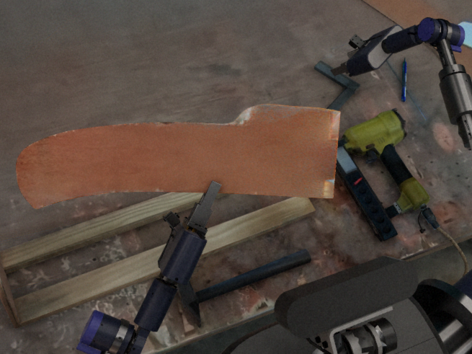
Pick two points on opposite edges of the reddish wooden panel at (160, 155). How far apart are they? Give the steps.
True span ≈ 56.5 cm
Endpoints: (16, 161), (337, 149)
Apparent span = √((337 − 16)² + (161 − 149)²) = 321 px
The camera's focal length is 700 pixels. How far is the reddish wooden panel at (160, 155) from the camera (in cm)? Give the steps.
Distance from the camera = focal length × true span / apparent span = 700 × 56.5 / 321 = 123.2 cm
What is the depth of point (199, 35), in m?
1.94
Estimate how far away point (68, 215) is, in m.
1.56
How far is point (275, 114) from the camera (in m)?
1.29
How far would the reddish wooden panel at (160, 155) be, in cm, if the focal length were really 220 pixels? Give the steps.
Distance from the camera = focal length × true span / apparent span = 220 × 56.5 / 321 = 38.7 cm
